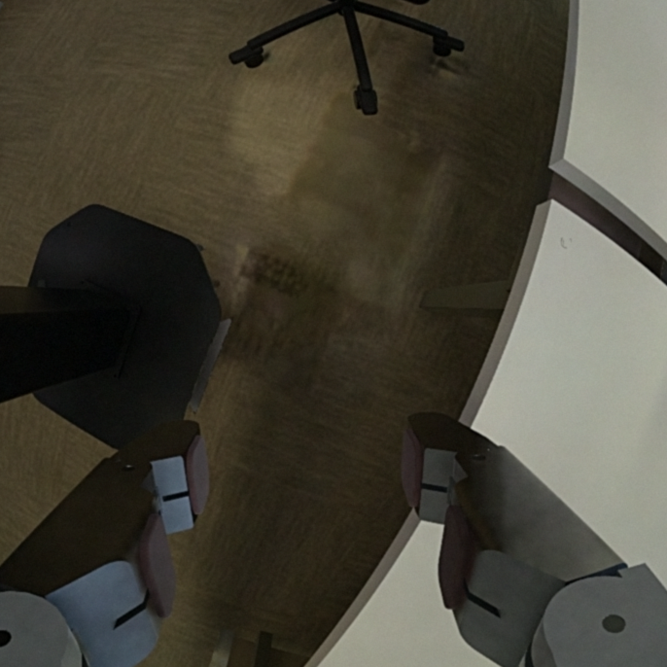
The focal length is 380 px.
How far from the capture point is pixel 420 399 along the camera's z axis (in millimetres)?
1039

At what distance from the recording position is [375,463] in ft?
3.437

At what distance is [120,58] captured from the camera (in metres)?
0.912

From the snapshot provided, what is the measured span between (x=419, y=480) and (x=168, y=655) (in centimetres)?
177.7

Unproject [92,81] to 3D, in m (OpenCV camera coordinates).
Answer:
(-0.815, -0.884, 0.913)

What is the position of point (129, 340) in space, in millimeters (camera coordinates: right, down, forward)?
(-436, 16, 730)

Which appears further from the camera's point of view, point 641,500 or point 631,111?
point 641,500

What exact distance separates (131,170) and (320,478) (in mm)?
1081

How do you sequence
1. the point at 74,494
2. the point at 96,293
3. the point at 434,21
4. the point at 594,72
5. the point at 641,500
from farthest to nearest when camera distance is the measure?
the point at 434,21 > the point at 96,293 > the point at 641,500 > the point at 594,72 > the point at 74,494

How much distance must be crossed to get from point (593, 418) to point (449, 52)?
1.169 m

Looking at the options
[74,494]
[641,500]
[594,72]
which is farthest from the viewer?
[641,500]

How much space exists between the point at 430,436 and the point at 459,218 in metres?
0.988

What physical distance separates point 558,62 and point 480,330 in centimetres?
107.8

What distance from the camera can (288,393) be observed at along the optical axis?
1021 mm

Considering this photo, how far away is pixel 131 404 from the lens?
2.464 ft

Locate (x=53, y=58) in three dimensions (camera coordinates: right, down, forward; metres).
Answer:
(-1.049, -1.071, 0.889)

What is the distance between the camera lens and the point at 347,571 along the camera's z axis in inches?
42.30

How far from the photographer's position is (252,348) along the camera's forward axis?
3.306 ft

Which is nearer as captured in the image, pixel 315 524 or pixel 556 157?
pixel 556 157

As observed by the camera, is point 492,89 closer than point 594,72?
No

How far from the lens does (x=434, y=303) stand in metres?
0.885

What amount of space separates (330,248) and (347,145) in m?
0.307

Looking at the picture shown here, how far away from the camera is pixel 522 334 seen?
26.8 cm
